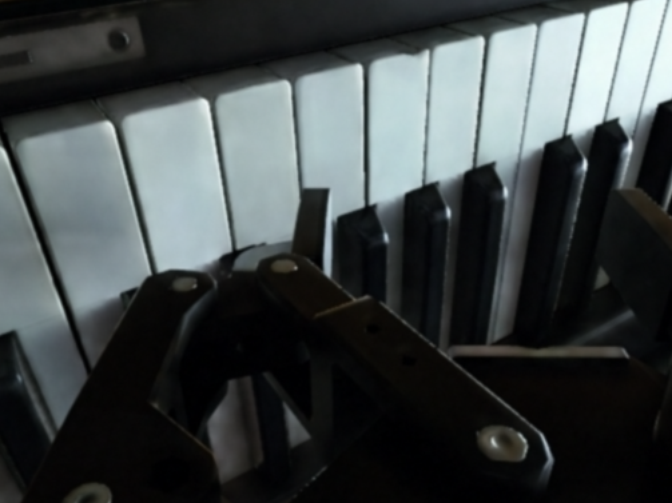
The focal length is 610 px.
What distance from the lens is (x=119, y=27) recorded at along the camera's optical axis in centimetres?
15.4

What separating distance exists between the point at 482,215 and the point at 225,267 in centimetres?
9.7

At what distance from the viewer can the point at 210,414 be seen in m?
0.118

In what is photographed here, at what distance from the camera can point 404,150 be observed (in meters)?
0.197

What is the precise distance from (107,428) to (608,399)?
71 mm

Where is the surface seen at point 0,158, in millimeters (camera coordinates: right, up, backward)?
(-74, 21, -135)

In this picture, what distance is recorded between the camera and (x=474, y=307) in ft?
0.797

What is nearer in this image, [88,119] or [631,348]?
[88,119]

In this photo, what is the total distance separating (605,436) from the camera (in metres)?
0.082

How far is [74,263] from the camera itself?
0.155 m

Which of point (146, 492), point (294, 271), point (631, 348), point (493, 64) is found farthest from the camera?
point (631, 348)

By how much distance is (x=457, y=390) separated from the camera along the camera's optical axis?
0.081 m

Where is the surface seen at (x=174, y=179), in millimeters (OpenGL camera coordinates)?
(-42, 19, -159)

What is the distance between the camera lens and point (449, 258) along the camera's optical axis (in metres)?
0.236

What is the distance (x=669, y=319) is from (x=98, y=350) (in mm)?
145

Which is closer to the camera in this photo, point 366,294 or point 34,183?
point 34,183

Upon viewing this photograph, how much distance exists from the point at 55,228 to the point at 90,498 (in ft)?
0.303

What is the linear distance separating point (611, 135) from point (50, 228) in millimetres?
210

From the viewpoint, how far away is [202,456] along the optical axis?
77 mm

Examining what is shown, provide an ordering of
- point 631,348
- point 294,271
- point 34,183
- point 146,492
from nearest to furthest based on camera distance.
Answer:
point 146,492
point 294,271
point 34,183
point 631,348

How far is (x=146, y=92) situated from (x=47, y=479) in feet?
0.375

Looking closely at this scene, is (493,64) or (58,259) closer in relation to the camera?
(58,259)

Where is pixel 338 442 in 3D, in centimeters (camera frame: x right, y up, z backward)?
(0.1, -3.3, -10.5)
